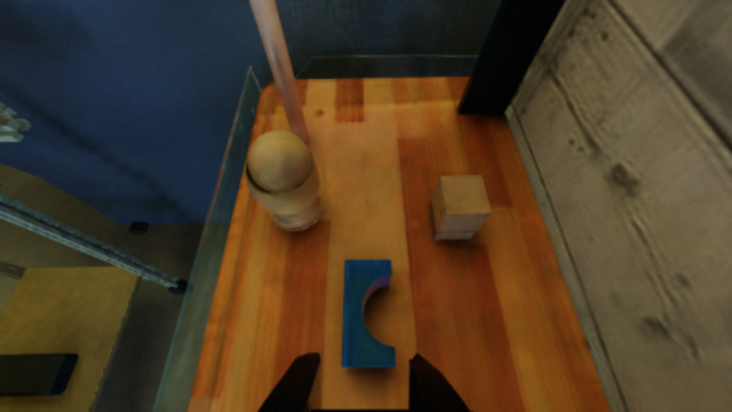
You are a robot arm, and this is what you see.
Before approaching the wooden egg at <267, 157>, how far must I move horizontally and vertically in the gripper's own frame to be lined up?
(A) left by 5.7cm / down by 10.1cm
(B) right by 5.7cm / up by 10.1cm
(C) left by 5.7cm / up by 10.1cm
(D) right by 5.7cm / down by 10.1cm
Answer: C
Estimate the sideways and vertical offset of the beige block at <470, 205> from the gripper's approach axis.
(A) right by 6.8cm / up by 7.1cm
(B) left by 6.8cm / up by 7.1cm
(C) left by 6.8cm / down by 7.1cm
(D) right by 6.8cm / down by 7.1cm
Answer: A
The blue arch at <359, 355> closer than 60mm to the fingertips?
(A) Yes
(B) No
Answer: A
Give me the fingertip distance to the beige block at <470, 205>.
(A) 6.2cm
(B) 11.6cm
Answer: B
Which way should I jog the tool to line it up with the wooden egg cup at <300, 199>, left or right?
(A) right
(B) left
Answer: B
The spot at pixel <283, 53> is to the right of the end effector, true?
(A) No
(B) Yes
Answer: A
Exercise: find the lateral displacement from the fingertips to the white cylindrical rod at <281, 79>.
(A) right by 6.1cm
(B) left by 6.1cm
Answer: B
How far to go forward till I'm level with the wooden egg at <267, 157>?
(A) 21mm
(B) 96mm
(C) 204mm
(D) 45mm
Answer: D
